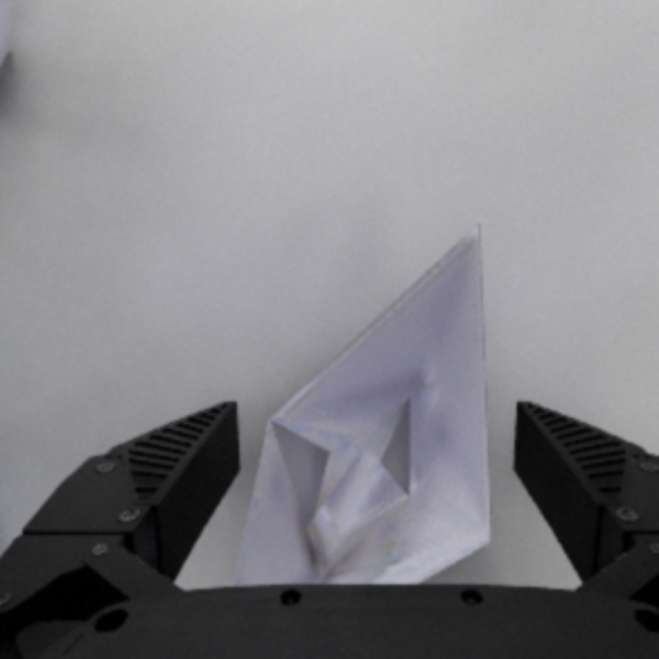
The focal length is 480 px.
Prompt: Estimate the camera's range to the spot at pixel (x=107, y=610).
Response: Along the camera's viewing axis, the spot at pixel (x=107, y=610) is 6.8cm out.

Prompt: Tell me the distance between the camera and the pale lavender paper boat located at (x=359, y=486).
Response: The pale lavender paper boat located at (x=359, y=486) has a depth from the camera of 16.5cm.

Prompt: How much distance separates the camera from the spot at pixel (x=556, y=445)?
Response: The image puts the spot at pixel (x=556, y=445) at a depth of 13.6cm.

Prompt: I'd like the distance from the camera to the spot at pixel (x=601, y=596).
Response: From the lens, the spot at pixel (x=601, y=596) is about 6.3cm away.

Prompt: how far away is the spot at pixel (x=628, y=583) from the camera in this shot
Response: Judging by eye, the spot at pixel (x=628, y=583) is 8.3cm from the camera.

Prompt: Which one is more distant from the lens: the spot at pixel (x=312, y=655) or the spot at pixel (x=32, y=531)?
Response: Between the spot at pixel (x=312, y=655) and the spot at pixel (x=32, y=531), the object deeper in the scene is the spot at pixel (x=32, y=531).

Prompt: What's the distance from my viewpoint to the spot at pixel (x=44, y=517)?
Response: Judging by eye, the spot at pixel (x=44, y=517) is 11.6cm from the camera.

